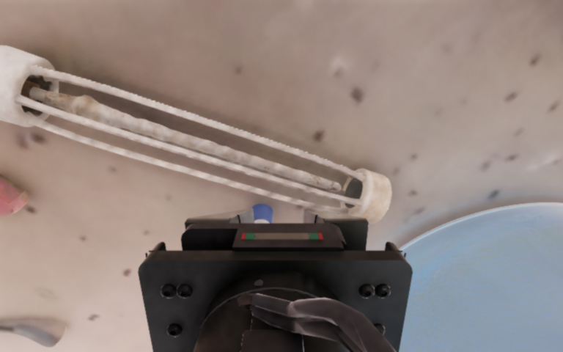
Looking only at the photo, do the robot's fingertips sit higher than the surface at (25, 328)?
Yes.
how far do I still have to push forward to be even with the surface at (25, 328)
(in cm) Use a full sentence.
The approach depth from the fingertips to the surface at (25, 328) is about 4.8 cm.
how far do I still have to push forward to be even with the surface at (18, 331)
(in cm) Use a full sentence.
The approach depth from the fingertips to the surface at (18, 331) is about 4.8 cm.
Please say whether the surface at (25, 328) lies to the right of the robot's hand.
No
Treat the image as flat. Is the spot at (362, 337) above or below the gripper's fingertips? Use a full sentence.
The spot at (362, 337) appears below the gripper's fingertips in the image.
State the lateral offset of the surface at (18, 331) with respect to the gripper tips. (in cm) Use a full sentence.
To be in line with the surface at (18, 331), the fingertips should slide 28.4 cm to the left.
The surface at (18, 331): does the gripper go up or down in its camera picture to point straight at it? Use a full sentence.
In the wrist camera image, pointing straight at the surface at (18, 331) requires the gripper to move down.
